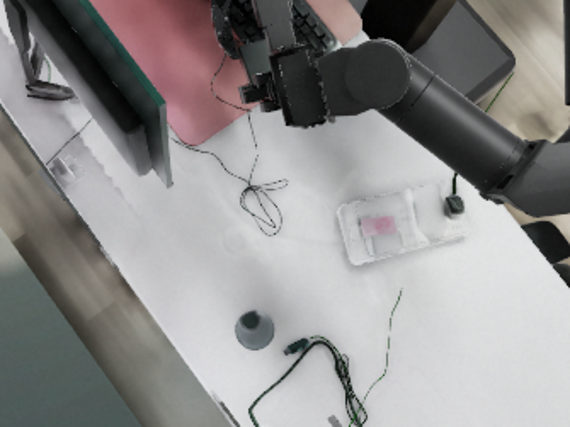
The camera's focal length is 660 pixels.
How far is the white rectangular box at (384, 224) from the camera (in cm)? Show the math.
Real size ≈ 19.1 cm
Endpoints: (343, 236), (449, 208)
Apparent size = √((449 − 343)² + (236 − 208)²) = 110 px
Distance = focal length × real size / apparent size = 660 × 19.1 / 110 = 114.6 cm
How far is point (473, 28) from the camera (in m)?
1.836
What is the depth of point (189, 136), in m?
1.162
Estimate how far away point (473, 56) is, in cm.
181.9
